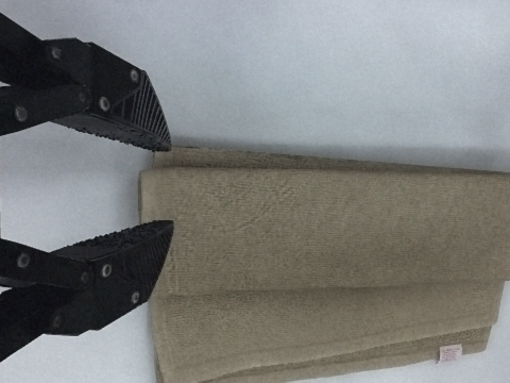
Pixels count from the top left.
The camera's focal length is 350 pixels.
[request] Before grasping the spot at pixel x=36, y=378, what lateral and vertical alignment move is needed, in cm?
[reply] 11.4 cm to the left / 13.6 cm down
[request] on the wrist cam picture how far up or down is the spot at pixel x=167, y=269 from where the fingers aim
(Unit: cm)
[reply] 5.6 cm down
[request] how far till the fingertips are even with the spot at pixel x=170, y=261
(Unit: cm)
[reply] About 3.1 cm
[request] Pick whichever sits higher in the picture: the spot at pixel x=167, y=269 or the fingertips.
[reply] The fingertips
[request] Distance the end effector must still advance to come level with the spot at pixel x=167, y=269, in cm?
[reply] About 3.1 cm
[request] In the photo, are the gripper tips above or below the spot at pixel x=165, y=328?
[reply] Above
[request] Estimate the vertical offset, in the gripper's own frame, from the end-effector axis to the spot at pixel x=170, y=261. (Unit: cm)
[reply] 5.0 cm down
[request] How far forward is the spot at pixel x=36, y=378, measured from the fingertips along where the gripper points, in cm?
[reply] About 3.8 cm
